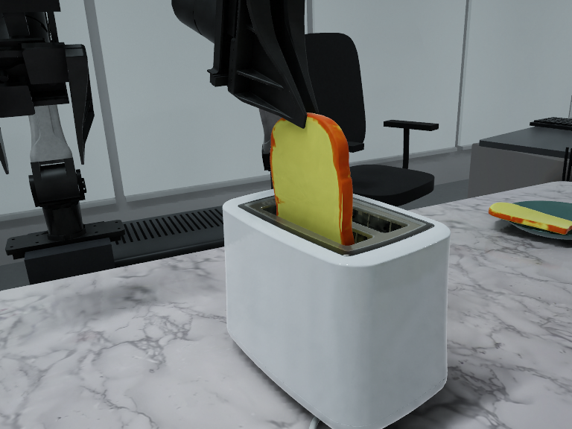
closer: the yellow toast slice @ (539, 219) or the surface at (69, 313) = The surface at (69, 313).
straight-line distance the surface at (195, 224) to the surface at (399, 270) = 90.0 cm.
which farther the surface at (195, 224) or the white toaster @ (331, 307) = The surface at (195, 224).
